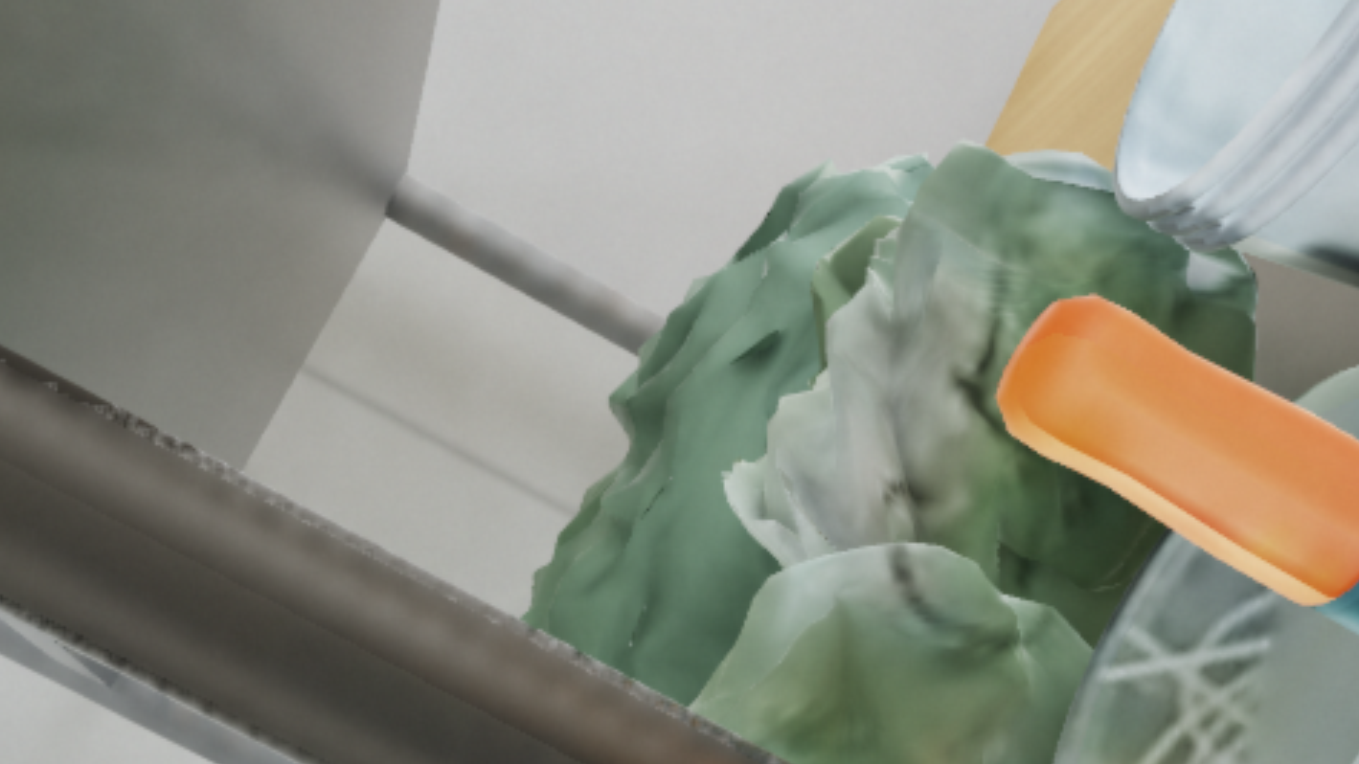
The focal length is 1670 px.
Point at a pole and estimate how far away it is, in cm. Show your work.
Pixel: (1323, 483)
Edge pixels: (1246, 574), (1331, 425)
Apparent size = √((1331 − 1246)² + (574 − 425)²) = 172 px
Actual size ≈ 3.1 cm
Depth = focal length × actual size / apparent size = 1670 × 3.1 / 172 = 30.1 cm
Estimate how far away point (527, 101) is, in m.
1.41
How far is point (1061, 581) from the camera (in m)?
0.60
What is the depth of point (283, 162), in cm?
83.1
